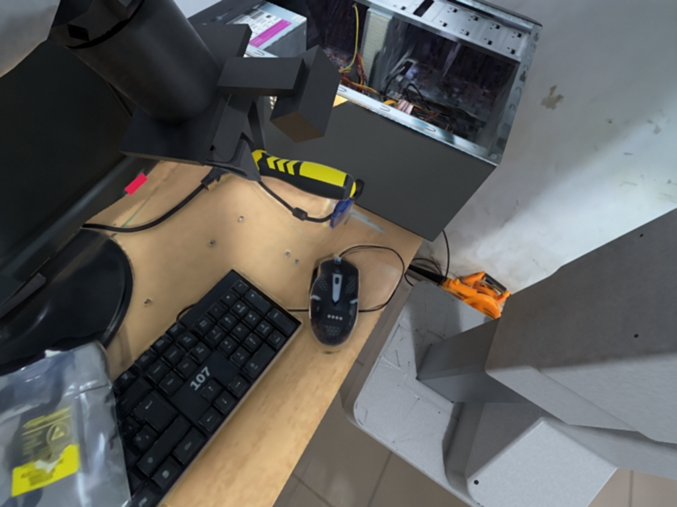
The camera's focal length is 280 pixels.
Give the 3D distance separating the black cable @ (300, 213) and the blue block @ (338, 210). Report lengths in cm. Approx. 5.5 cm
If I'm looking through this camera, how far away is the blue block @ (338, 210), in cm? Approx. 38.0 cm
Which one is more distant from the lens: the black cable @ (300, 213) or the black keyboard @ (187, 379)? The black cable
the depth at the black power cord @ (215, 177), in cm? Approx. 43.3 cm
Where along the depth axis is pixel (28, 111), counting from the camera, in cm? Approx. 24.7 cm
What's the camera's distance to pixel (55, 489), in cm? Approx. 23.6 cm
